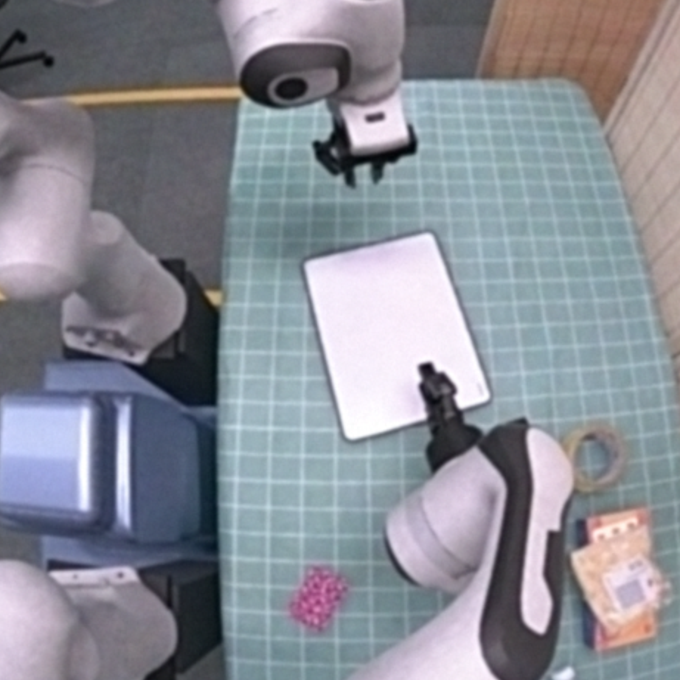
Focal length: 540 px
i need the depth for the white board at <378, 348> Roughly 807 mm
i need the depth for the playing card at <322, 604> Roughly 695 mm
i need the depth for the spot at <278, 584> Roughly 709 mm
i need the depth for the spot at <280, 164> Roughly 927 mm
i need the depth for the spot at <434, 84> Roughly 976 mm
